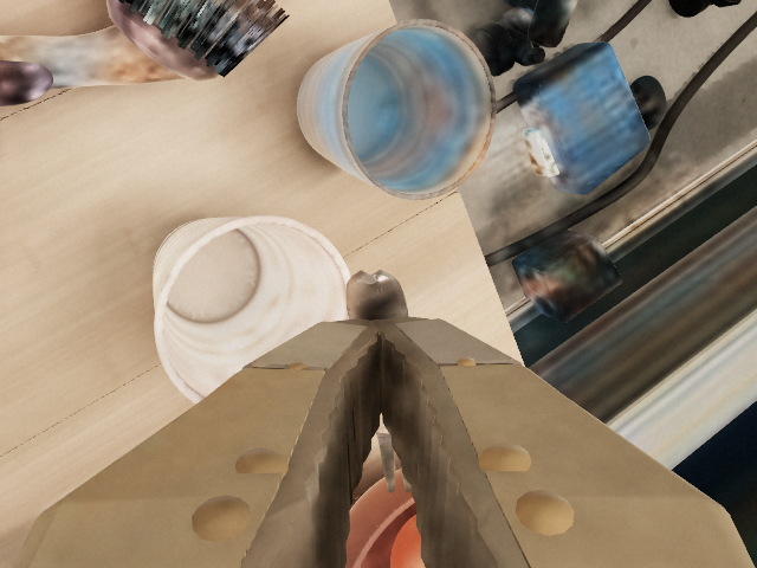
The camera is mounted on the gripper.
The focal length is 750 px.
Q1. How far is the blue cup seen at 386,123 from me, looking through this camera?
A. 23.7 centimetres
B. 6.9 centimetres
C. 12.8 centimetres
D. 43.7 centimetres
A1. D

Q2. How much is the width of the blue cup seen at 386,123?
A. 4.1 centimetres
B. 2.7 centimetres
C. 9.3 centimetres
D. 6.2 centimetres
A2. C

